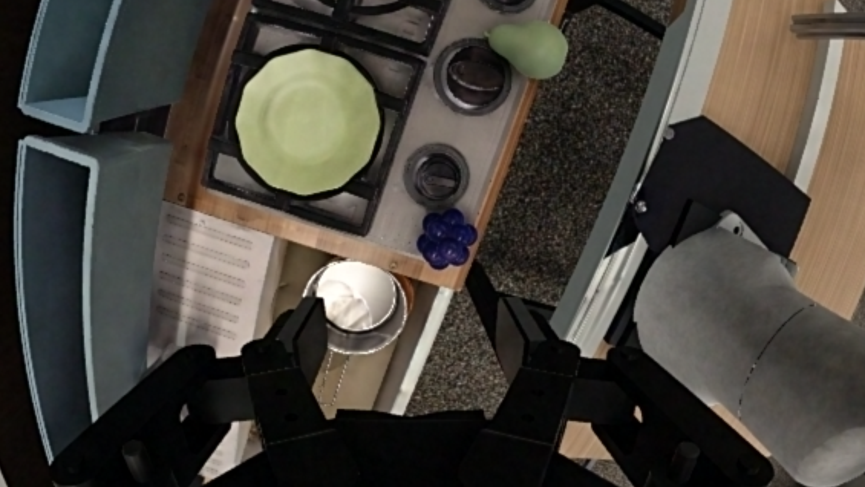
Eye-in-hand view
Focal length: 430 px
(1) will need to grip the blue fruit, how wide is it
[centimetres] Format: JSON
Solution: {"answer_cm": 4.6}
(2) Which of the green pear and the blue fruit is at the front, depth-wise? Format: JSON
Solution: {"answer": "green pear"}
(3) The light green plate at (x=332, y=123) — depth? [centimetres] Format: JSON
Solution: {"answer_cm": 27.8}
